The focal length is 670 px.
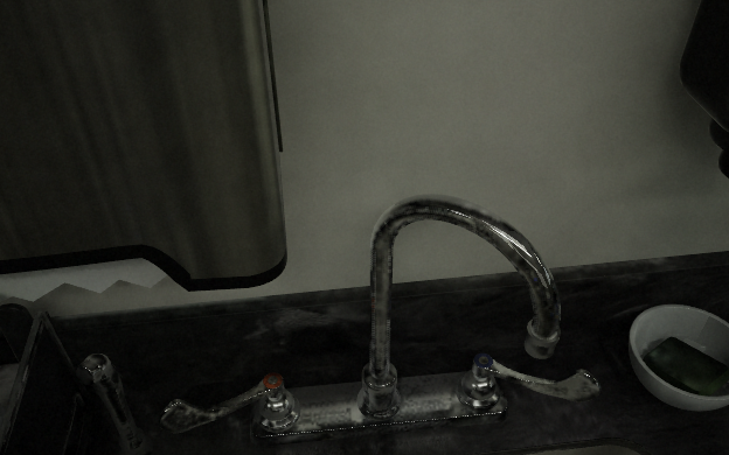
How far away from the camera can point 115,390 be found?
1.857ft

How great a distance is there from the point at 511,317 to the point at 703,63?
1.042 feet

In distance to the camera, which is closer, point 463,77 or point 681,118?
point 463,77

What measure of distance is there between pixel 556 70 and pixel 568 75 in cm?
1.2

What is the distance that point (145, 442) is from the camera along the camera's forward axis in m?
0.634

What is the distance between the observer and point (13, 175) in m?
0.285

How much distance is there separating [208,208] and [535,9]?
11.95 inches

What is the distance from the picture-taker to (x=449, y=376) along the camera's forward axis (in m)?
0.688

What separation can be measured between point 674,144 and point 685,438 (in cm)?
28.8

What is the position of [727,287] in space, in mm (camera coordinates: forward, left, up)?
(707, -384, -64)

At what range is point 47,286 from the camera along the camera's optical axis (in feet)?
1.331

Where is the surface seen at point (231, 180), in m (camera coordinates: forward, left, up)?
(0.310, 0.062, 0.022)

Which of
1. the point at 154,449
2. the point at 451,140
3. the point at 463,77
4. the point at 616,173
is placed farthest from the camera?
the point at 154,449

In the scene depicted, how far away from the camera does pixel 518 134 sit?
56.2 centimetres

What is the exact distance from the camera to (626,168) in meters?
0.603

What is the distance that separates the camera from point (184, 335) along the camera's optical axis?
0.646 meters

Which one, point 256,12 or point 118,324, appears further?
point 118,324
